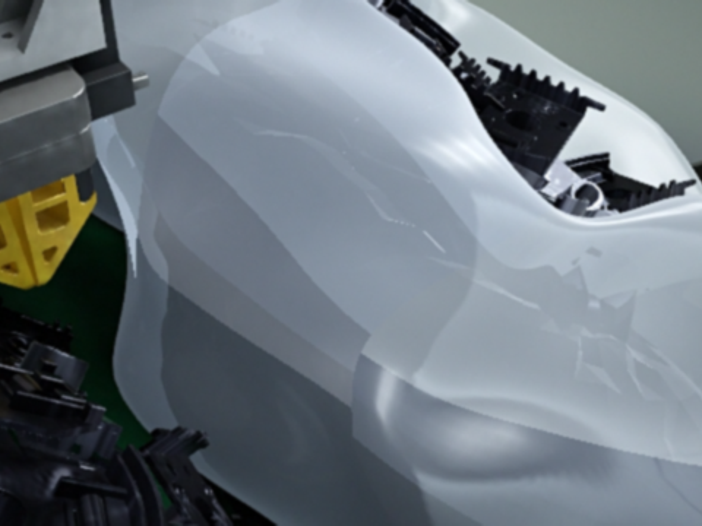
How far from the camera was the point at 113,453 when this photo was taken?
0.816 ft

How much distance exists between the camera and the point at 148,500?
0.655ft

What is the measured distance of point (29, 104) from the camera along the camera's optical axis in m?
0.22

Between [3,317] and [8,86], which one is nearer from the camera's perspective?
[8,86]

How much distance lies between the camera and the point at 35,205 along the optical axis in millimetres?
302

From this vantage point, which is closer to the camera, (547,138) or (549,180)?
(547,138)

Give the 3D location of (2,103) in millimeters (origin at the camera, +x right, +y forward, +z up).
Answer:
(-82, 218, 38)

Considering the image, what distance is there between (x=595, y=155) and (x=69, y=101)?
0.28 metres

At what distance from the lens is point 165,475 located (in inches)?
9.20

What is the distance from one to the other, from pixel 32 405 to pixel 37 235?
12.2cm

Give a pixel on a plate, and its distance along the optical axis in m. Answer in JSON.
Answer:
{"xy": [43, 393], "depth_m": 0.207}

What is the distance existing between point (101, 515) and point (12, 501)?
0.02 m

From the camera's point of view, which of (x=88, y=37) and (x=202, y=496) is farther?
(x=202, y=496)

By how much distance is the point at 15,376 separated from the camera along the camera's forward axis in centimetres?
21.3

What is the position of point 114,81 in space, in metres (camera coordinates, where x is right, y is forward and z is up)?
(-0.061, 0.238, 0.047)

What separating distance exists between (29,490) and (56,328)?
0.519ft

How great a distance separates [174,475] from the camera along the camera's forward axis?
245mm

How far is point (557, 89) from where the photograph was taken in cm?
35.5
